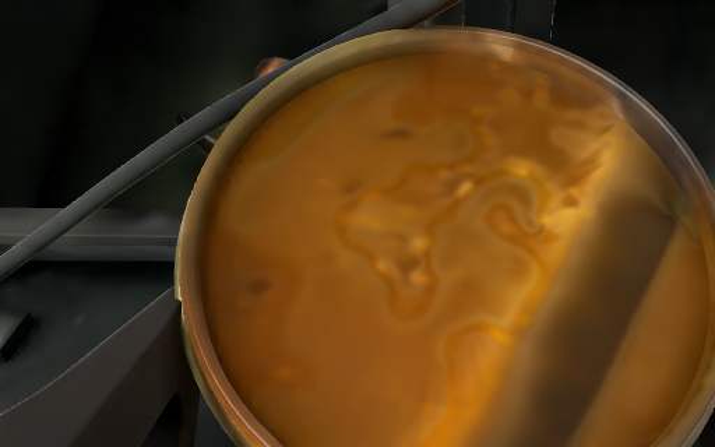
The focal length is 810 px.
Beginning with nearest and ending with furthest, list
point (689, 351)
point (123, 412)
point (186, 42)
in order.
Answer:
point (123, 412), point (689, 351), point (186, 42)

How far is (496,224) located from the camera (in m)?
0.111

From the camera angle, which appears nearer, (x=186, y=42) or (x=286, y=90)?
(x=286, y=90)

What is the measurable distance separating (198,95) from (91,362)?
0.259 m

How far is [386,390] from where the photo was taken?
0.100 metres

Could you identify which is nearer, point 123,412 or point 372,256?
point 123,412

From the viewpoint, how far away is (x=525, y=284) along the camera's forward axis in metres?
0.107

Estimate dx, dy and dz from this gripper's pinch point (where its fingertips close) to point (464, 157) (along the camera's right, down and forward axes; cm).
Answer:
(0.3, -2.3, 0.1)

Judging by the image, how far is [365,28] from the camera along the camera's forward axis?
12.1 centimetres

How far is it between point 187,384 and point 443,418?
0.112ft

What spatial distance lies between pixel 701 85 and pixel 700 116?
20 mm

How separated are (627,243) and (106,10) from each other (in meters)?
0.316

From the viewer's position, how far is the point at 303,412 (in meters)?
0.099

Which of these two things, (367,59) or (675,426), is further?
(367,59)

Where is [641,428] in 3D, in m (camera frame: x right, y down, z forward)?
(0.034, 0.025, 0.097)

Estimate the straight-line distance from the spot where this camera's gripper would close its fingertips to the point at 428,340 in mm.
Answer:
12

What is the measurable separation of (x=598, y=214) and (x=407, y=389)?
0.036 m

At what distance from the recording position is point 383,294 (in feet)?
0.349

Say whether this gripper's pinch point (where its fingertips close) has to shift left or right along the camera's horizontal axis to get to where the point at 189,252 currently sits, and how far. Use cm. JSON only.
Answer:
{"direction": "left", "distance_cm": 3.4}

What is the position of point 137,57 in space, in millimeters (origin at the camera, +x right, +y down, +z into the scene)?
(-94, -71, 347)

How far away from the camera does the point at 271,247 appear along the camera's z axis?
0.109m

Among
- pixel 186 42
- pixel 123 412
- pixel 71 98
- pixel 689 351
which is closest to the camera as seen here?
pixel 123 412

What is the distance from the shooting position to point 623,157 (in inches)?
4.54

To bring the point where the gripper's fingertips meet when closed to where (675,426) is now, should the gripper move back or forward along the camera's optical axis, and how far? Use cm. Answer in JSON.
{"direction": "back", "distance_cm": 2.2}

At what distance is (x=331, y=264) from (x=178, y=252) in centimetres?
2.0

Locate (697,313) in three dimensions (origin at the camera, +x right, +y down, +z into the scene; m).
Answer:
(0.044, 0.012, 0.104)

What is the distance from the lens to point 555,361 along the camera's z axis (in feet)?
0.335
